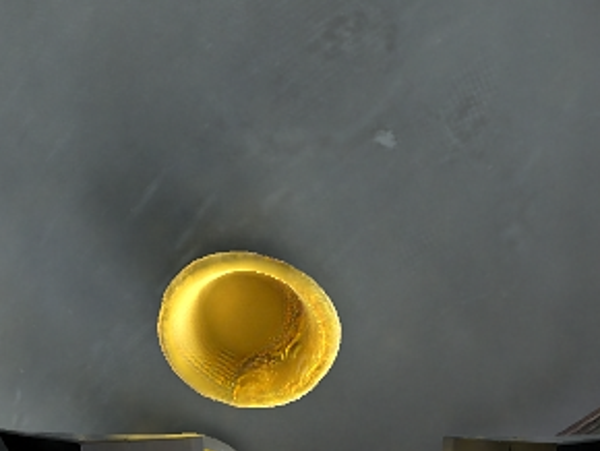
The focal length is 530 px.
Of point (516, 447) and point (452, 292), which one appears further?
point (452, 292)

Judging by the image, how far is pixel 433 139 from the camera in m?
0.17

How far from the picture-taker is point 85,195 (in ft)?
0.61

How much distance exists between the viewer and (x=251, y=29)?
0.16 metres

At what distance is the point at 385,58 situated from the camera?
16.4cm

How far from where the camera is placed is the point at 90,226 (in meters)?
0.19

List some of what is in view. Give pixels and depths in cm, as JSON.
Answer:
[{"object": "yellow tart shell", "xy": [259, 303], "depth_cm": 19.7}]

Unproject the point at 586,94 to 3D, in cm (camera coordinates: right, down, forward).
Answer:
(9.8, -4.7, 16.2)

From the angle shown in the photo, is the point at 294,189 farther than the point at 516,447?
Yes

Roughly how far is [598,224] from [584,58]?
0.207 feet

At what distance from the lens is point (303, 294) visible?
0.18 m

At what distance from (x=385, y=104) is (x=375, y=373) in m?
0.11

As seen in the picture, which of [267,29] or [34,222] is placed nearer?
[267,29]

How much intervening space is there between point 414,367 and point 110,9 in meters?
0.18

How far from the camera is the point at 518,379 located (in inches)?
8.26

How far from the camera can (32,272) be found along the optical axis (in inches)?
7.94

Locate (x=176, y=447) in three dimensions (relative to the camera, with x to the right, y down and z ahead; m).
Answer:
(-0.034, 0.060, 0.135)
